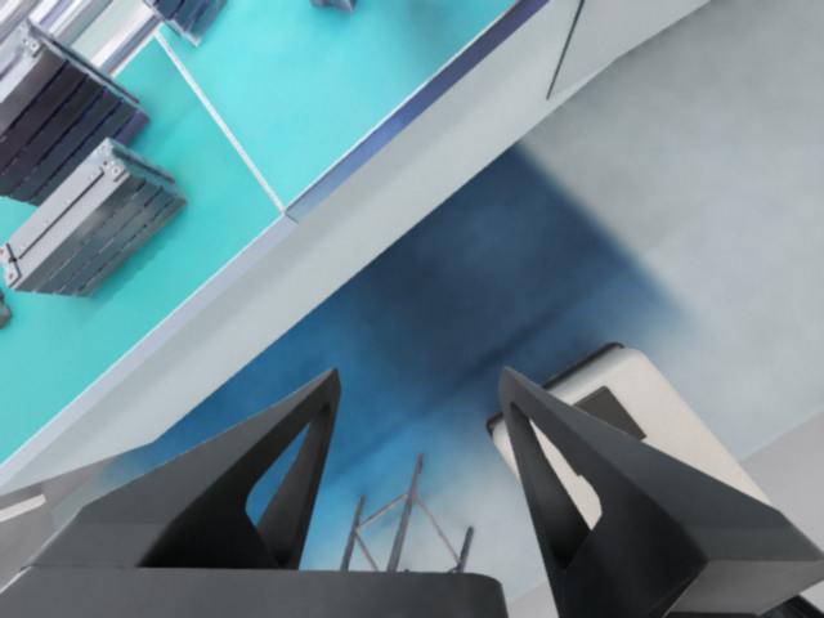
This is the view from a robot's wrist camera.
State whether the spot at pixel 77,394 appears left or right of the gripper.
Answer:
Left, judging by the image.
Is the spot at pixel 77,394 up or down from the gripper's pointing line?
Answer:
Move the gripper down.
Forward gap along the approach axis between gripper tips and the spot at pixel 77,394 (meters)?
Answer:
Around 0.110 m to go.
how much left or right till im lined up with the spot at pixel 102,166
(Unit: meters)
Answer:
It's 0.293 m to the left.
